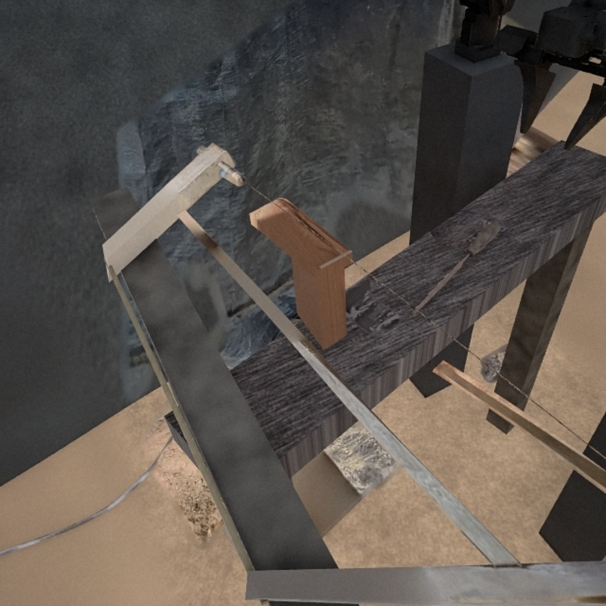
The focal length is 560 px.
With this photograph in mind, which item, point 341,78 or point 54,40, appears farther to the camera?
point 341,78

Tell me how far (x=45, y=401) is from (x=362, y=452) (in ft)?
2.81

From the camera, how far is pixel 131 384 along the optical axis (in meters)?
1.70

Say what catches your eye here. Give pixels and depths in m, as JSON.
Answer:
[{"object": "small brown wooden block", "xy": [322, 278], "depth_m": 0.690}, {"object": "thin grey cord", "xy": [11, 550], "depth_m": 1.473}]

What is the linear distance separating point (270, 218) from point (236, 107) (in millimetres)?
476

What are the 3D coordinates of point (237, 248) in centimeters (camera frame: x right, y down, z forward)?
(-17.3, -14.3, 148.4)

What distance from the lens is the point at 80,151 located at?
39.35 inches

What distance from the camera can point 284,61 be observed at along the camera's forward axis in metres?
1.13

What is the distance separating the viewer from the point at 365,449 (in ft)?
5.19

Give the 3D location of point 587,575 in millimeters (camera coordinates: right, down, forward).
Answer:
(205, 196, 406)

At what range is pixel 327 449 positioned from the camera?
1591 millimetres

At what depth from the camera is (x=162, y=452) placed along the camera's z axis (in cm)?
164.3

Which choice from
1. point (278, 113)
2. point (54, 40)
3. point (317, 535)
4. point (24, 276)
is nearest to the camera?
point (317, 535)

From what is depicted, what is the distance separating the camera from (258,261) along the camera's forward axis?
1621 mm

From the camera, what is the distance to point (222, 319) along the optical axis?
1769 mm

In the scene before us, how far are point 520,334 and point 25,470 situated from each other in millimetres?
1417

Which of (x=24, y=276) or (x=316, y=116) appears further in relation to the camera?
(x=316, y=116)

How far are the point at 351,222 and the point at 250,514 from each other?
144.5cm
